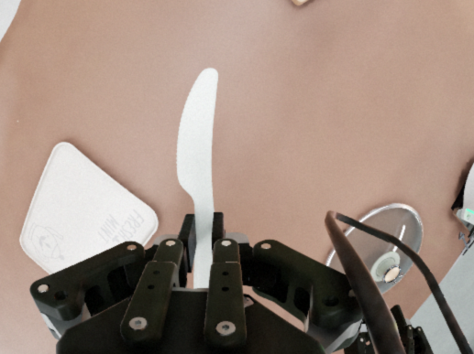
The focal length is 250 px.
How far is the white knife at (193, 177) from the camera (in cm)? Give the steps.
Real span ≈ 2.1 cm
Endpoints: (177, 177), (211, 178)
Span in pixels = √((211 − 177)² + (178 − 177)²) = 34 px
Depth = focal length × real span ÷ span in pixels = 250 × 2.1 ÷ 34 = 15.4 cm
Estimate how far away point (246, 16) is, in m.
0.34
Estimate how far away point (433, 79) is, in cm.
35.7
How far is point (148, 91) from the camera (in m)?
0.36
